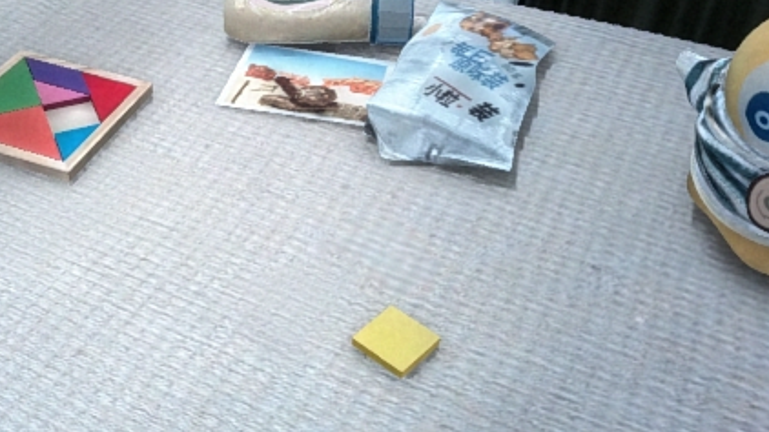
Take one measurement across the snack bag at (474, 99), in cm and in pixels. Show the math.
Actual size ≈ 9.9 cm
Opposite edges: (393, 69), (522, 117)
Size in pixels = sqrt((522 - 393)^2 + (117 - 69)^2) = 138 px
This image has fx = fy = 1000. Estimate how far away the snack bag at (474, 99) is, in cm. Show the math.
Distance from the camera = focal length * actual size / size in pixels = 1000 * 9.9 / 138 = 71.7 cm
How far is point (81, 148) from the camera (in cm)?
70.2
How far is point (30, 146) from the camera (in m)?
0.704
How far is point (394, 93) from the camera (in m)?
0.712
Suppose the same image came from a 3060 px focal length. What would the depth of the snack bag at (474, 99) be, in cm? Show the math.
Distance from the camera = focal length * actual size / size in pixels = 3060 * 9.9 / 138 = 219.5 cm
